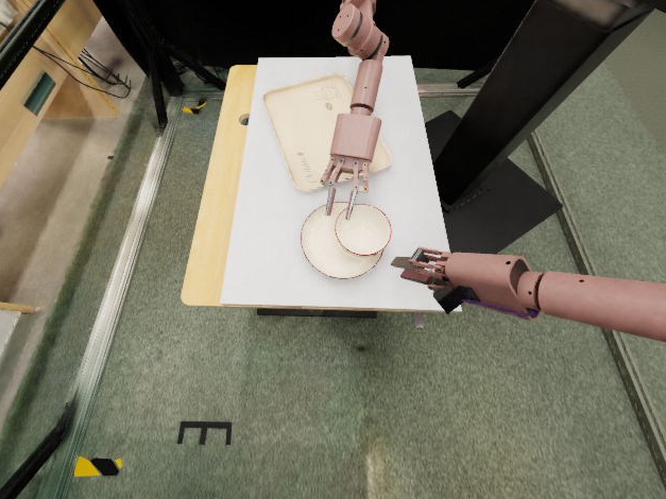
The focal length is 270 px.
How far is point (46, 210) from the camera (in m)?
1.392
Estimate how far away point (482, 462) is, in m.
0.923
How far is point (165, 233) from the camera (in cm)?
131.6
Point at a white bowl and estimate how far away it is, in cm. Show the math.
Location: (356, 236)
Endpoints: (336, 240), (389, 221)
Size in the image = sqrt((389 - 336)^2 + (240 - 221)^2) = 56 px
Actual size ≈ 11.9 cm
Distance from the camera = focal length * actual size / size in the image = 270 * 11.9 / 56 = 57.4 cm
